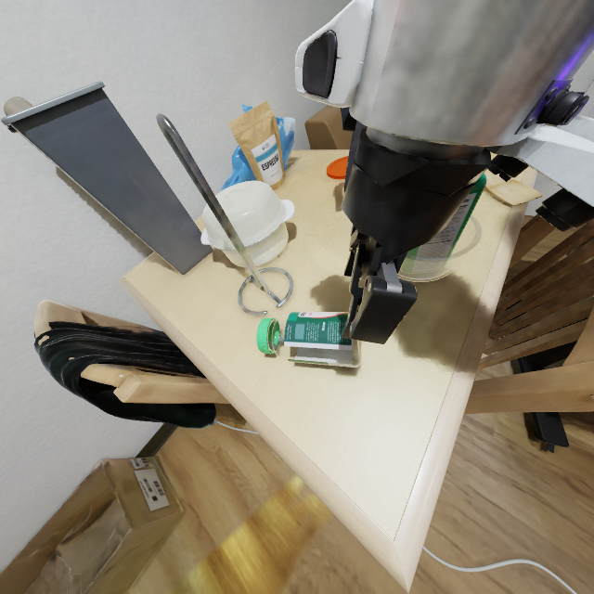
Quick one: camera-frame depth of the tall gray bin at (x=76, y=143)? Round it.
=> Approximately 33 cm.
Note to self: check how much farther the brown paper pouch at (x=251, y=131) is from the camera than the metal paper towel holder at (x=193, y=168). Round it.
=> Approximately 37 cm.
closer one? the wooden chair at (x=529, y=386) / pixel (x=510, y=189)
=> The wooden chair at (x=529, y=386).
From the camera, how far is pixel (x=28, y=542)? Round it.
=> Approximately 74 cm.
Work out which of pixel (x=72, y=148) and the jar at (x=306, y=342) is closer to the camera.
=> The jar at (x=306, y=342).
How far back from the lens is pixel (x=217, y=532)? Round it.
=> Approximately 82 cm.
